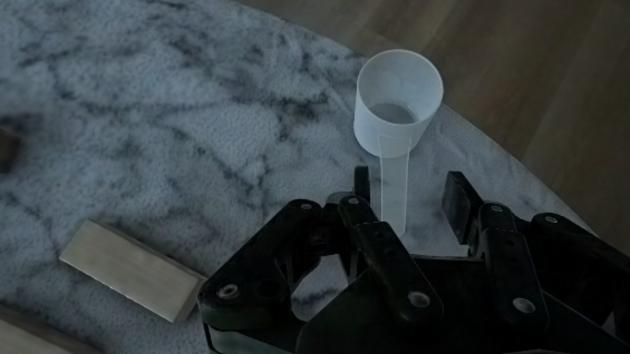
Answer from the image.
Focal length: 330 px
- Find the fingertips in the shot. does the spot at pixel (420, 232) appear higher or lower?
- Lower.
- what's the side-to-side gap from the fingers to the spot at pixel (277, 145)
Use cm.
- Left by 7.8 centimeters.
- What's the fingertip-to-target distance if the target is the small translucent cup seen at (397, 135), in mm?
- 26 millimeters.
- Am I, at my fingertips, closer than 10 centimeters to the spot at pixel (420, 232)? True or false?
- True.
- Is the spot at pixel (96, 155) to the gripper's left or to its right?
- Left.
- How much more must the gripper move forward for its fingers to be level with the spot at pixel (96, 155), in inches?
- 1.4 inches.
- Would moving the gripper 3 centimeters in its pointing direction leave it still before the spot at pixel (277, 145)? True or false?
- True.
